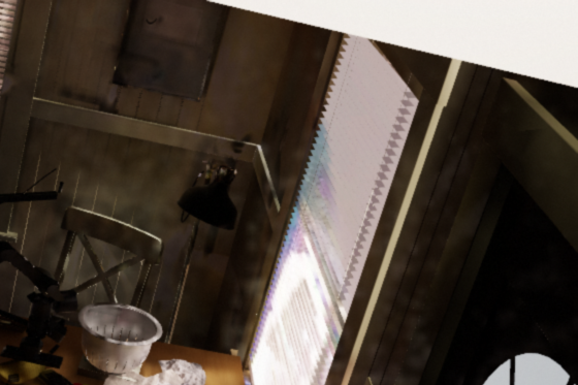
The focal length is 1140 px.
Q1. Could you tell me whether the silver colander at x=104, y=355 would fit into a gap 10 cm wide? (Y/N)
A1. N

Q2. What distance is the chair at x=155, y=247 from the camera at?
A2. 423 cm

